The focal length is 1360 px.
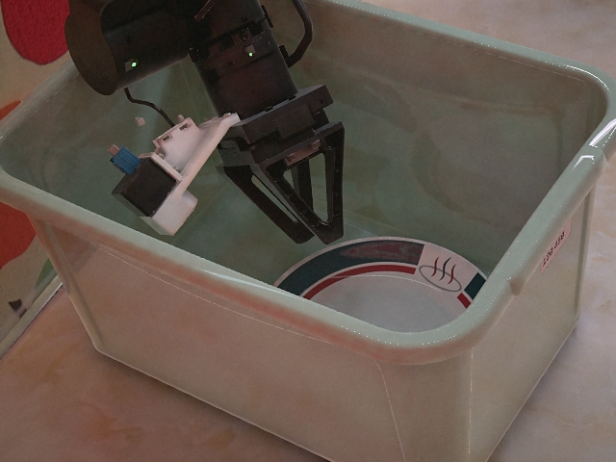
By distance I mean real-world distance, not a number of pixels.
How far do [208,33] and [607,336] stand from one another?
1.117 feet

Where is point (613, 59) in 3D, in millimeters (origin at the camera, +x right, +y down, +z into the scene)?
(256, -144, 1143)

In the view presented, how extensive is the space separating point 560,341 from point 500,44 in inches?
8.14

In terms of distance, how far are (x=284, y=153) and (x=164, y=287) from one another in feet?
0.397

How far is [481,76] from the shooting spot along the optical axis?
0.885 meters

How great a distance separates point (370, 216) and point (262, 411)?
20.5 centimetres

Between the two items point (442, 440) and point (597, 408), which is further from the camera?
point (597, 408)

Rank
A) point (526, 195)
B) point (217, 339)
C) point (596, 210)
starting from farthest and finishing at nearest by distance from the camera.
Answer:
point (596, 210)
point (526, 195)
point (217, 339)

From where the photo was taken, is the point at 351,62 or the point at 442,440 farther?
the point at 351,62

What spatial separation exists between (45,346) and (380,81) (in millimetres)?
312

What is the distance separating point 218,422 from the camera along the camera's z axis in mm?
928

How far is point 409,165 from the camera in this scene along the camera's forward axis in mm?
973

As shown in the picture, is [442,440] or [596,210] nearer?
[442,440]

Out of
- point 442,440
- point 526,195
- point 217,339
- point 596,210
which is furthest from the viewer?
point 596,210

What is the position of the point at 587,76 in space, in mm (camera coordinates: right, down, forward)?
(171, -95, 835)

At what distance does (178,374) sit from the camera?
931mm

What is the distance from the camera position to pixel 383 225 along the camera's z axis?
1.031 m

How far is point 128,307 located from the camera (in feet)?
2.935

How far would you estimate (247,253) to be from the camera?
3.399 feet

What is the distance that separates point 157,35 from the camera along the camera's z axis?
85.8 centimetres

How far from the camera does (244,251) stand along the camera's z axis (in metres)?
1.038

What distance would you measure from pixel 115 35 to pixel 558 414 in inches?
14.80

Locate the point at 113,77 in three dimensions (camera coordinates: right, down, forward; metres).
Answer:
(-0.122, -0.096, 0.854)
